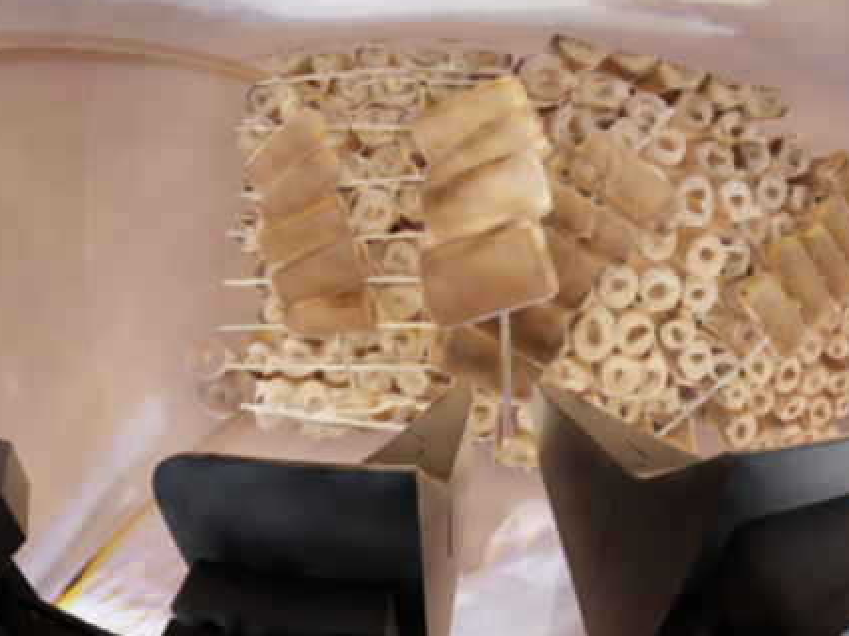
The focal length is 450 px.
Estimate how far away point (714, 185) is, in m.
0.152
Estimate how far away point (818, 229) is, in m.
0.148
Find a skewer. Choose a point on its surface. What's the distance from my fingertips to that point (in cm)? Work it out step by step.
Where the fingertips would meet: pixel (501, 401), depth ≈ 11.2 cm
Skewer: pixel (488, 255), depth ≈ 12.0 cm
Ahead = object depth - fingertip depth = 12.0 - 11.2 = 0.8 cm
Right of the fingertips ≈ -0.3 cm
Down from the fingertips ≈ -3.9 cm
Total distance = √(ahead² + right² + down²) = √(0.8² + (-0.3)² + (-3.9)²) = 4.0 cm
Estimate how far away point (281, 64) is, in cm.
16.5
